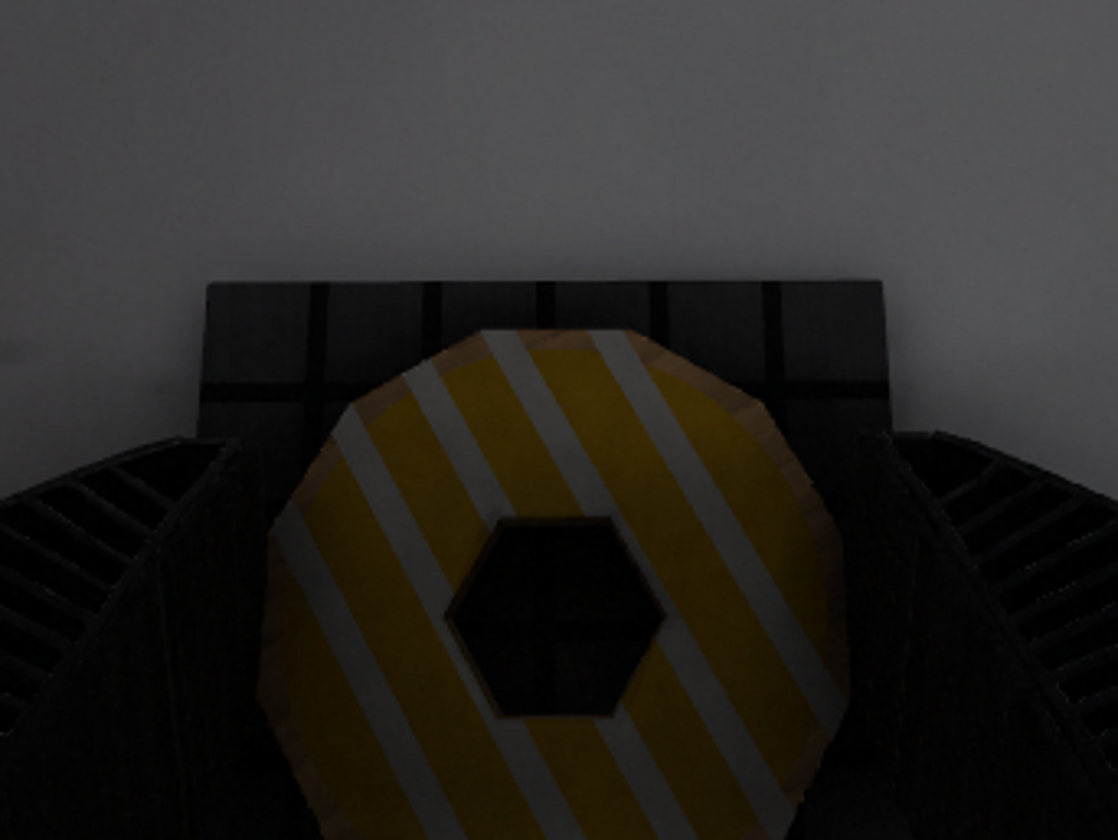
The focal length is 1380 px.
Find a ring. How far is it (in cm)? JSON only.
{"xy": [743, 671], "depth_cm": 12.5}
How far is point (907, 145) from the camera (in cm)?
15.5
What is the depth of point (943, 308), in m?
0.15
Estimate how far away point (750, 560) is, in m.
0.13
